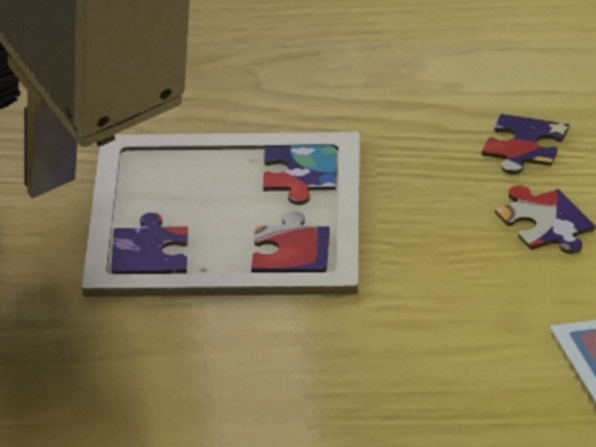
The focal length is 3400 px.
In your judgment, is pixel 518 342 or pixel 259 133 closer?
pixel 518 342

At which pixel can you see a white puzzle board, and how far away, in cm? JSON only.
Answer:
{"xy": [219, 230], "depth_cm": 138.2}

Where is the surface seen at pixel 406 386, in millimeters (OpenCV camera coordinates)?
(42, 62, 1299)

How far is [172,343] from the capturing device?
132.5cm

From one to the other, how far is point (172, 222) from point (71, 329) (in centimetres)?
7.8

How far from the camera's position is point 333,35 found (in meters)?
1.508

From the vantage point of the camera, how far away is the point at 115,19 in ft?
3.891

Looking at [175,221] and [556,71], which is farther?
[556,71]

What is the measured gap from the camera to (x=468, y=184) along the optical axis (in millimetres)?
1410

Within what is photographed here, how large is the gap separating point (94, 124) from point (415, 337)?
175 millimetres

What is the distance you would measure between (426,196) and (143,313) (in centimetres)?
13.8

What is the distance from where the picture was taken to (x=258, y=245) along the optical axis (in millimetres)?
1372

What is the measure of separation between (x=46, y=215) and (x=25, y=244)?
0.072 feet

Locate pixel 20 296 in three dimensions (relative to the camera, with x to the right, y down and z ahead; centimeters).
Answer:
(-11.1, 2.9, 135.4)

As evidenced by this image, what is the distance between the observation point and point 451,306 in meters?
1.340

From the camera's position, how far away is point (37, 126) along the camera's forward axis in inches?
51.23

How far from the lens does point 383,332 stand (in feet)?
4.354
